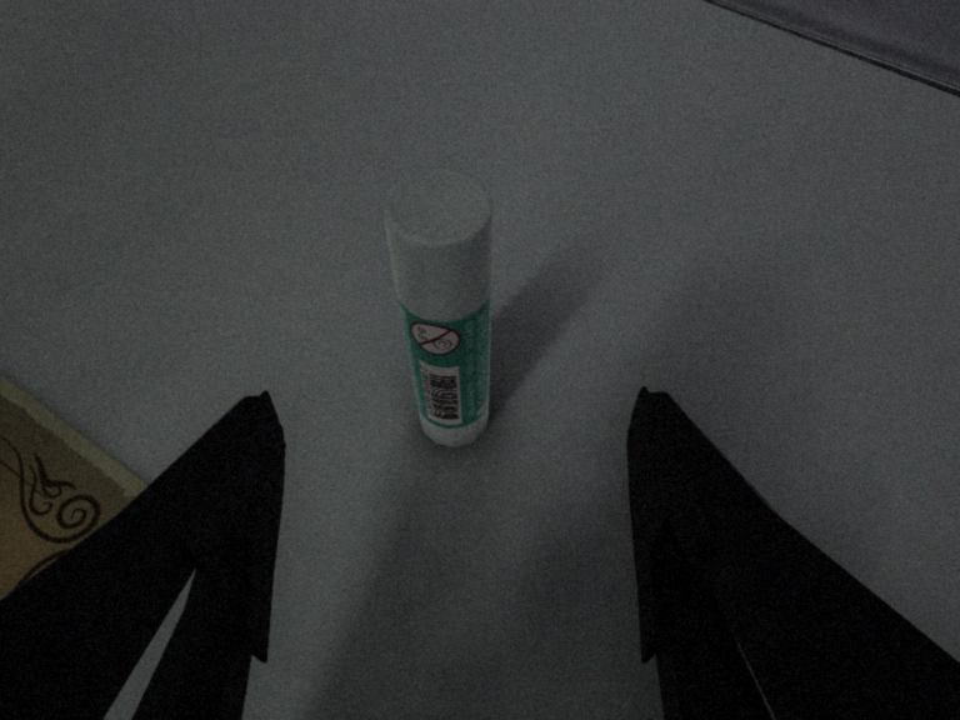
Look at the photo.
(1) From this photo, how wide is the glue stick located at [445, 273]?
Solution: 19 millimeters
(2) Let me know the depth of the glue stick located at [445, 273].
Solution: 110 millimeters
(3) Along its longest axis, how long is the glue stick located at [445, 273]?
Solution: 28 millimeters
